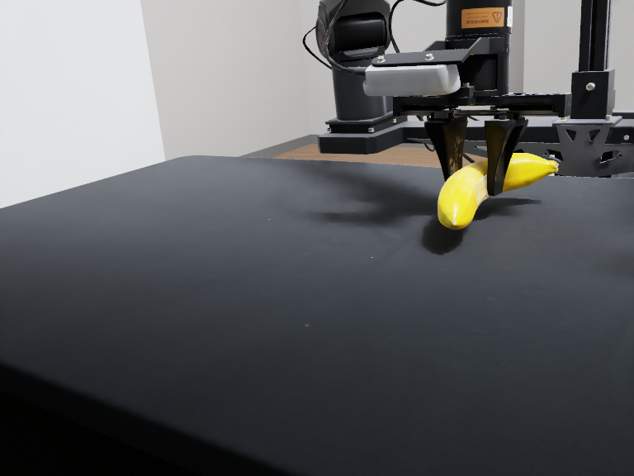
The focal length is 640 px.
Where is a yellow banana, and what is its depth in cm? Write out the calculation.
Position in the image: (460, 188)
Opposite edges: (448, 178), (480, 204)
Size in pixels = sqrt((480 - 448)**2 + (204 - 178)**2) = 41 px
Actual size ~ 3.5 cm
Distance from the camera = focal length * actual size / size in pixels = 640 * 3.5 / 41 = 54.6 cm
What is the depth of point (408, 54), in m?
0.54
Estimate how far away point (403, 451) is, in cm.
29.1
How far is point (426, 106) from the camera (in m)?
0.61
